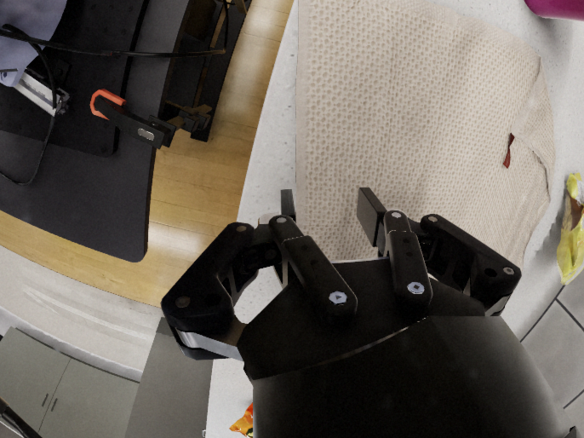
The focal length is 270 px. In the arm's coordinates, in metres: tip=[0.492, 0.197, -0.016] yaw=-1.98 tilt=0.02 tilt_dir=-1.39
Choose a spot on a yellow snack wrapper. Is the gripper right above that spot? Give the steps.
Yellow snack wrapper: pixel (580, 212)
Where the gripper would land: (315, 180)
Error right in the image ≈ 0.347 m
Error up in the image ≈ -0.033 m
Image right, in the arm's axes = (cos(yaw), sin(yaw)) = (cos(-1.98), sin(-1.98)) = (-0.398, -0.917)
Image up, in the arm's axes = (-sin(yaw), cos(yaw)) = (0.917, -0.398)
Move = error right * image right + error up * image up = 0.347 * (-0.398, -0.917) + (-0.033) * (0.917, -0.398) = (-0.168, -0.305) m
Target = tip + move = (0.492, 0.197) + (-0.168, -0.305) = (0.324, -0.108) m
Length of the move = sqrt((-0.168)^2 + (-0.305)^2) = 0.348 m
Lined up (within 0.02 m)? 0.348 >= 0.02, so no
